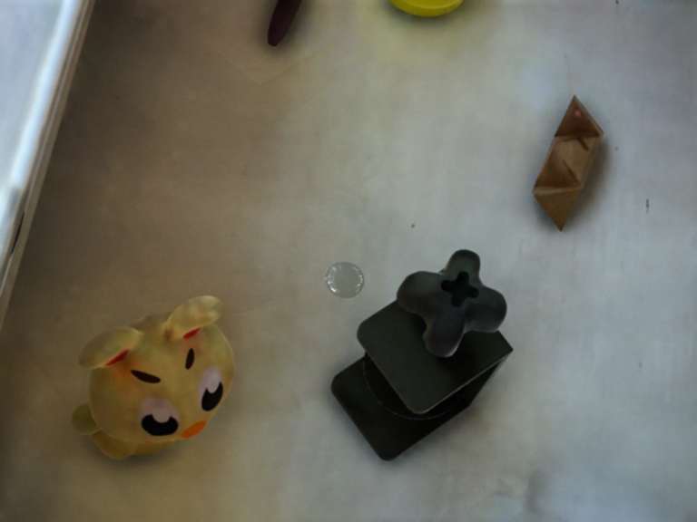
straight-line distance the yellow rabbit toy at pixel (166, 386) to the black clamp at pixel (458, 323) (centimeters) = 11.7
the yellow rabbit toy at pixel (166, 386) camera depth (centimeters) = 63.1
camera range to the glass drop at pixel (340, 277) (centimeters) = 75.9
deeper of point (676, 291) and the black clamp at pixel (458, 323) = point (676, 291)
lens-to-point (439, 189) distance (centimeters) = 79.6
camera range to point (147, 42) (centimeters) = 80.4
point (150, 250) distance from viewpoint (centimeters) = 75.8
